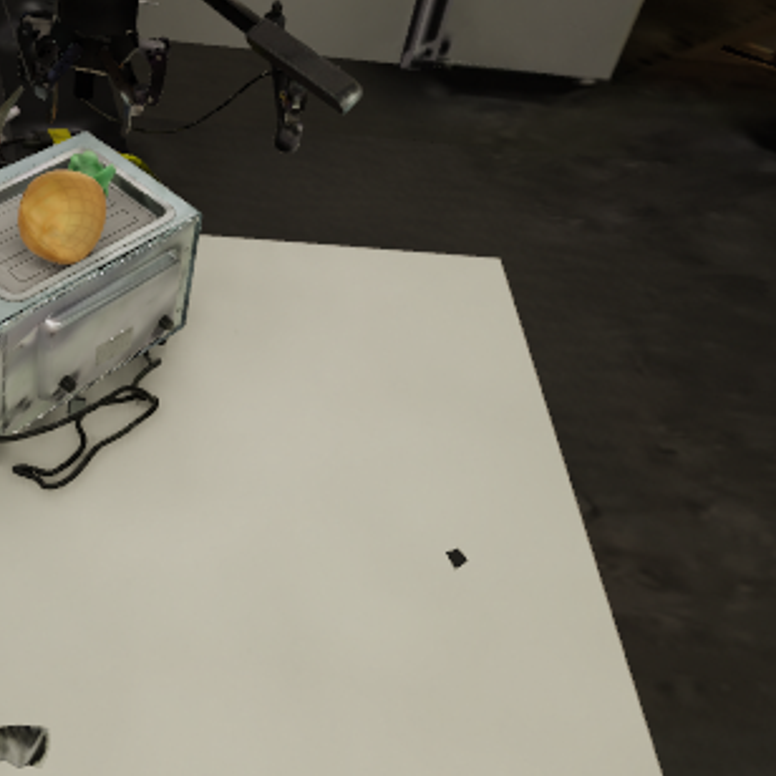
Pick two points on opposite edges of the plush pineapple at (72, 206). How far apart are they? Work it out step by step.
Physical size: about 8.0 cm
Edge pixels: (25, 191), (105, 218)
Apparent size = sqrt((105 - 25)^2 + (218 - 191)^2) = 84 px
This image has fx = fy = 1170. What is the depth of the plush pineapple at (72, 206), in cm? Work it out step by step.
Distance from the camera = focal length * physical size / apparent size = 1170 * 8.0 / 84 = 111.4 cm
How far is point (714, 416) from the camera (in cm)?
259.5
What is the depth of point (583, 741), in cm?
112.9
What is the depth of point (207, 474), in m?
1.27
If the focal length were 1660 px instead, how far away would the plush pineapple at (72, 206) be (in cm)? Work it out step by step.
Distance from the camera = focal length * physical size / apparent size = 1660 * 8.0 / 84 = 158.1 cm
